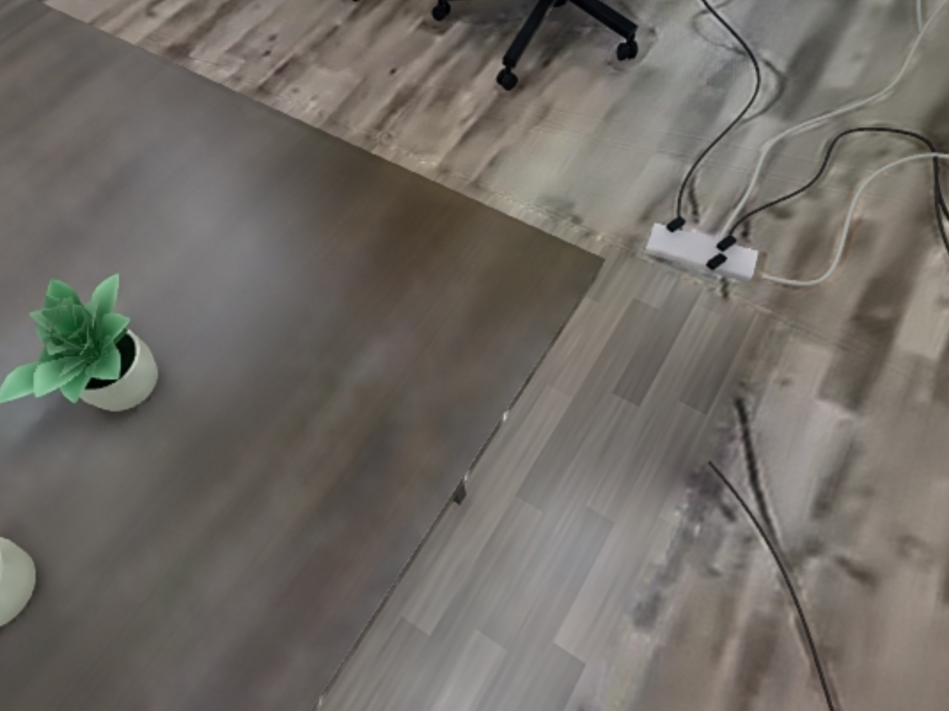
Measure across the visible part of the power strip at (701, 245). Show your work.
True size ≈ 25.6 cm
Opposite edges: (651, 231), (755, 261)
Apparent size = √((755 − 651)² + (261 − 231)²) = 108 px
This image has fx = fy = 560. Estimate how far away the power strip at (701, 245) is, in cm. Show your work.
Depth = focal length × true size / apparent size = 560 × 25.6 / 108 = 132.7 cm
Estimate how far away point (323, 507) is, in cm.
40.7
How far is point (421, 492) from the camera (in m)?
0.409
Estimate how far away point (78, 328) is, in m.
0.392
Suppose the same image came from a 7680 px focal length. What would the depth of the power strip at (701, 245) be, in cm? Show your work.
Depth = focal length × true size / apparent size = 7680 × 25.6 / 108 = 1820.4 cm
